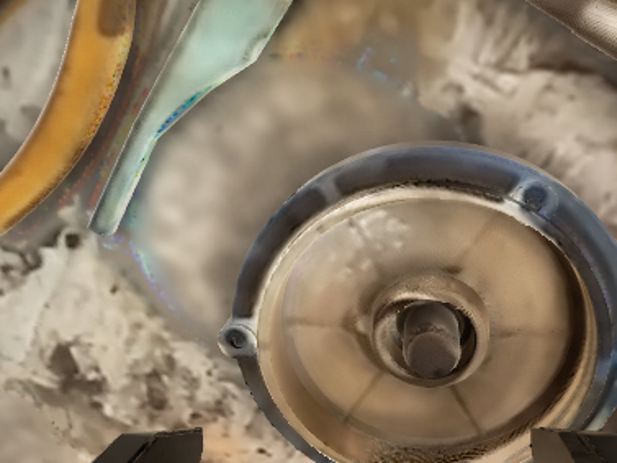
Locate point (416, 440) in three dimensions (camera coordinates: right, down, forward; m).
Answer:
(0.036, 0.070, 0.188)

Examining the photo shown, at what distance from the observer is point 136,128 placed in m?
0.165

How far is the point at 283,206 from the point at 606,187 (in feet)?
0.298

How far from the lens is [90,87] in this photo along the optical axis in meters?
0.156

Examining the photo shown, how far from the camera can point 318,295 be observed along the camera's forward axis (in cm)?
17.6

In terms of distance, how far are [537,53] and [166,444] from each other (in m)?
0.129

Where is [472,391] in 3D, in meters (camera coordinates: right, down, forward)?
(0.052, 0.051, 0.179)

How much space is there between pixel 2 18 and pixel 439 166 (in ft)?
0.412

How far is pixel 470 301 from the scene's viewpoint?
15.9 centimetres

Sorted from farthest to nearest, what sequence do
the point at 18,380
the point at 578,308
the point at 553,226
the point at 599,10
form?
the point at 18,380, the point at 578,308, the point at 553,226, the point at 599,10

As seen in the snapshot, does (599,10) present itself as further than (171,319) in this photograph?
No

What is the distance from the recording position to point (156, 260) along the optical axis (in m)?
0.188

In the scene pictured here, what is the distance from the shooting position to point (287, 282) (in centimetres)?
17.4

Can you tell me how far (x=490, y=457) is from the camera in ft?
0.575

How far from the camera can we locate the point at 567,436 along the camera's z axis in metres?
0.108

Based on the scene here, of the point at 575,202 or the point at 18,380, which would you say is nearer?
the point at 575,202

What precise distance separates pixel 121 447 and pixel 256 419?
9.5cm

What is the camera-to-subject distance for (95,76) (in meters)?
0.155

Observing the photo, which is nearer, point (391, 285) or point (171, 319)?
point (391, 285)

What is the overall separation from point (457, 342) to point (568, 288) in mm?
37

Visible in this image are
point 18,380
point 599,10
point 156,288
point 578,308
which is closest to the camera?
point 599,10

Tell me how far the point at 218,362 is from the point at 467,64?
124mm

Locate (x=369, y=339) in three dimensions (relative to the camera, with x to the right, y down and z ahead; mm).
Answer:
(19, 34, 178)
